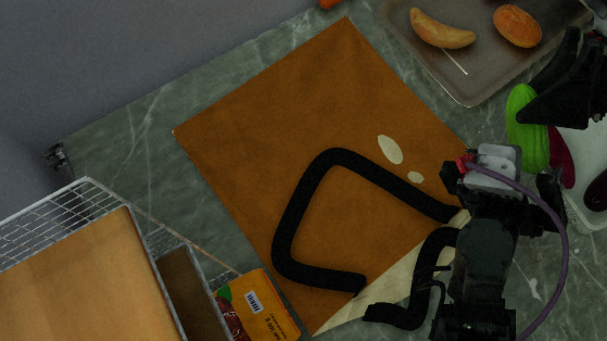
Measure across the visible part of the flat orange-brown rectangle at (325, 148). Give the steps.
Real size ~ 45.2 cm
Opposite edges: (269, 66), (429, 299)
Apparent size = sqrt((429 - 269)**2 + (299 - 66)**2) = 283 px
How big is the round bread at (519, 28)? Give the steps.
Real size ~ 8.5 cm
Opposite edges: (499, 7), (535, 44)
Apparent size = sqrt((535 - 499)**2 + (44 - 7)**2) = 52 px
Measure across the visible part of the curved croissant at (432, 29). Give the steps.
Real size ~ 10.2 cm
Opposite edges: (410, 20), (467, 45)
Apparent size = sqrt((467 - 410)**2 + (45 - 20)**2) = 62 px
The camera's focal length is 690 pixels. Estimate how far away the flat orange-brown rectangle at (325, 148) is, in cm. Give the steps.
Depth = focal length * real size / apparent size = 690 * 45.2 / 283 = 110.2 cm
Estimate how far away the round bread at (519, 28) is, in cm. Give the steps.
Depth = focal length * real size / apparent size = 690 * 8.5 / 52 = 112.8 cm
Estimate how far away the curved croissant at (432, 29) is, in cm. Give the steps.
Depth = focal length * real size / apparent size = 690 * 10.2 / 62 = 113.5 cm
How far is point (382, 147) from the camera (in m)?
1.07
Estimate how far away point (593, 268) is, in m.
0.99
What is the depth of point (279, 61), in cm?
114.6
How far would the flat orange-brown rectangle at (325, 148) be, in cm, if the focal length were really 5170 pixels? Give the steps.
Depth = focal length * real size / apparent size = 5170 * 45.2 / 283 = 825.7 cm
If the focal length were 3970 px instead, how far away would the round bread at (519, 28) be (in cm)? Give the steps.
Depth = focal length * real size / apparent size = 3970 * 8.5 / 52 = 648.9 cm
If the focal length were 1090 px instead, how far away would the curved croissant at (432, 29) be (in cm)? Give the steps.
Depth = focal length * real size / apparent size = 1090 * 10.2 / 62 = 179.3 cm
